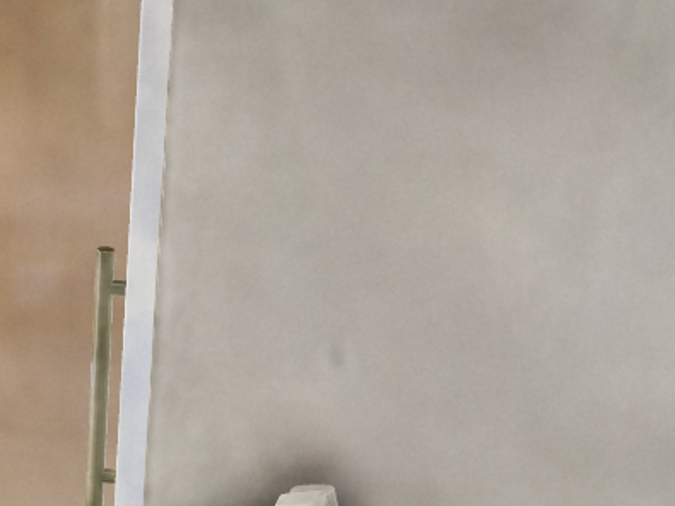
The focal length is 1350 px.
> Along the viewing direction, how far away is the point at [580, 197] in cm? Digits only.
24.0
> Which of the two, the point at [94, 229] or the point at [216, 452], is further from the camera?
point at [94, 229]
> Find the distance between the point at [176, 260] and the point at [417, 264]. Answer in cm. Digits only.
4.3
> I want to know how far the point at [417, 264] is from the camera. Answer in cm. Digits only.
24.3
> Any idea how far the point at [334, 132] is from the point at [216, 452] in cm? Digits only.
6.5
> Camera distance of the point at [658, 388] in cm? Digits only.
25.3
